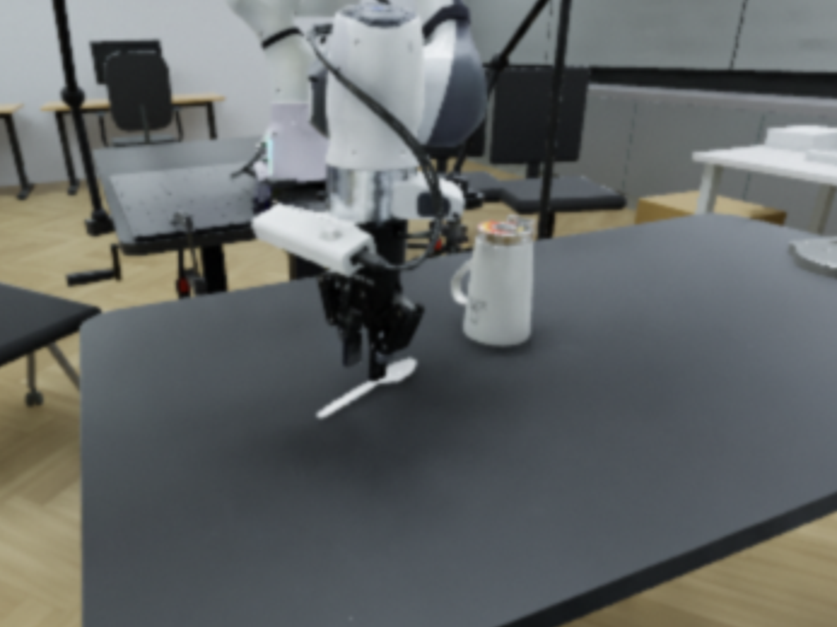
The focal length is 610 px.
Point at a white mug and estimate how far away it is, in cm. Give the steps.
Location: (500, 285)
Endpoints: (488, 344), (494, 246)
Span in pixels = sqrt((494 - 488)^2 + (344 - 246)^2) = 98 px
True span: about 12.5 cm
Distance from the camera = focal length * true span / span in pixels = 610 * 12.5 / 98 = 77.8 cm
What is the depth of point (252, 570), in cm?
45.6
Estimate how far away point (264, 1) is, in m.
1.029
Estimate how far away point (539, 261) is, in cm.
106.7
